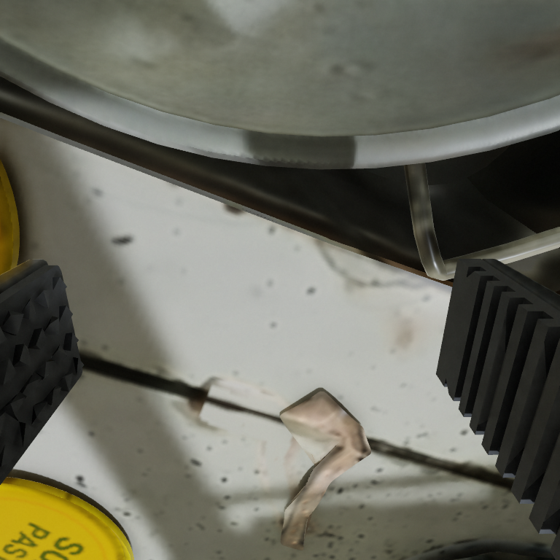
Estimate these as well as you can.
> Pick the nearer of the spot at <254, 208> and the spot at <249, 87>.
The closer one is the spot at <249, 87>.
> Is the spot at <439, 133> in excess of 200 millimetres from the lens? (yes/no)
no
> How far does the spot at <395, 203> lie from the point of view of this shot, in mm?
About 255 millimetres.
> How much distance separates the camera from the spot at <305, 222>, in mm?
Maybe 162 millimetres.
